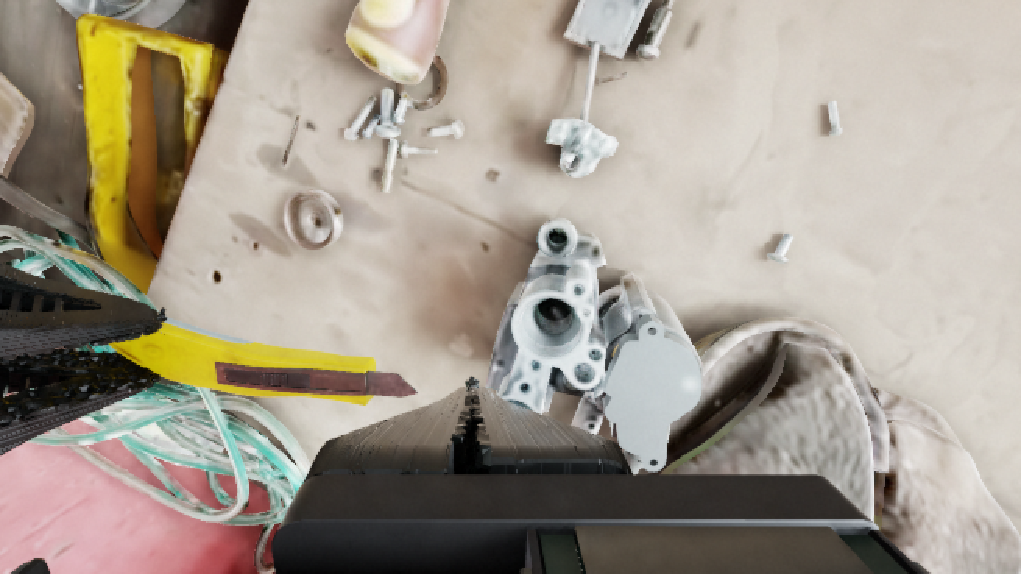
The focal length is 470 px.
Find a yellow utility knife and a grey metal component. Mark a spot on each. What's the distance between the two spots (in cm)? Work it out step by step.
Yellow utility knife: at (253, 370), depth ≈ 15.4 cm
Grey metal component: at (663, 384), depth ≈ 15.3 cm
Offset in the image plane ≈ 13.3 cm
Depth offset = 15.4 − 15.3 = 0.1 cm
Straight-line distance = √(offset in the image plane² + depth offset²) = √(13.3² + 0.1²) = 13.3 cm
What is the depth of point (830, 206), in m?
0.18
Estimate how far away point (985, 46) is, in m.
0.16
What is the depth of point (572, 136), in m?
0.17
